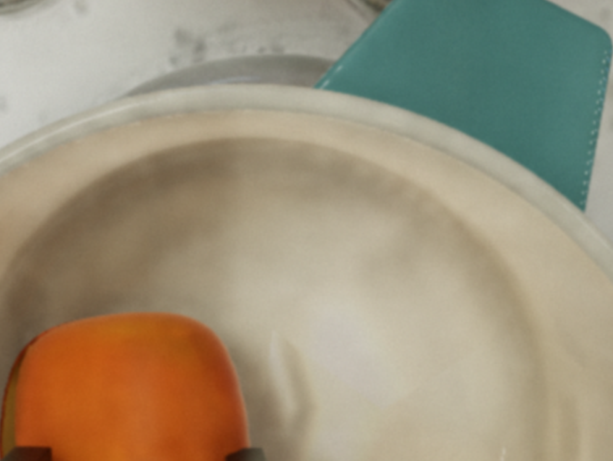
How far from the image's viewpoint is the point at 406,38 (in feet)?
0.31

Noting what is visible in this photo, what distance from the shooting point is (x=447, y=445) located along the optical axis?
0.16 meters

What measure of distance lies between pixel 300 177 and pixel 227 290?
0.086 ft

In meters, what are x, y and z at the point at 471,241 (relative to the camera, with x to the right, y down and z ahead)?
(0.030, 0.002, 0.150)

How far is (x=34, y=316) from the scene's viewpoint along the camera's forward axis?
0.493 ft

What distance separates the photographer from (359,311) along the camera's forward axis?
0.15 meters

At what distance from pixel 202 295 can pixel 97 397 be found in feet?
0.14

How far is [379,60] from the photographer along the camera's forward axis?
0.10 m

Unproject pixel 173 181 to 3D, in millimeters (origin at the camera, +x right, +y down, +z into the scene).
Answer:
(-26, -9, 149)

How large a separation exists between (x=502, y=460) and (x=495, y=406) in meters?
0.01

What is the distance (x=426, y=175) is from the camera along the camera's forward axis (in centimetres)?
12.6

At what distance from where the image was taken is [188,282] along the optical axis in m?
0.15

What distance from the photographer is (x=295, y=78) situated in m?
0.16

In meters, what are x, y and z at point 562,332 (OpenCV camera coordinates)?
(0.042, 0.017, 0.133)

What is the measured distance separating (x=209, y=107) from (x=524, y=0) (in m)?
0.04

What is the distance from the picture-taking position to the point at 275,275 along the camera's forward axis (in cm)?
15.2
